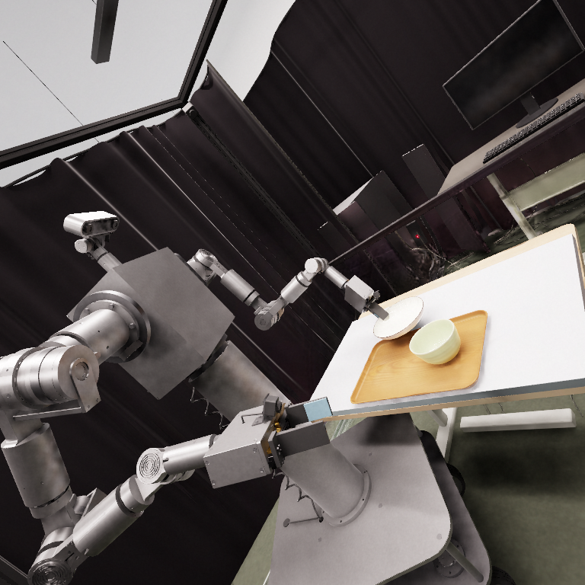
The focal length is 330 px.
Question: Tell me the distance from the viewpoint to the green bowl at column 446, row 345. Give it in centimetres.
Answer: 76.9

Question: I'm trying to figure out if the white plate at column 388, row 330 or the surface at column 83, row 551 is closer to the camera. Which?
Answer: surface at column 83, row 551

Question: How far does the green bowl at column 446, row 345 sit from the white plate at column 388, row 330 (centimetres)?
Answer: 29.3

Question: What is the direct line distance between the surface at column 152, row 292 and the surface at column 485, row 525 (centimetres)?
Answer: 127.3

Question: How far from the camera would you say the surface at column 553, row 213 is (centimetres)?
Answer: 224.1

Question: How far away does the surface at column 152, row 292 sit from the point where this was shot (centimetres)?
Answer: 78.0

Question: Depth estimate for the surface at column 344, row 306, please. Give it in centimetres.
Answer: 271.1

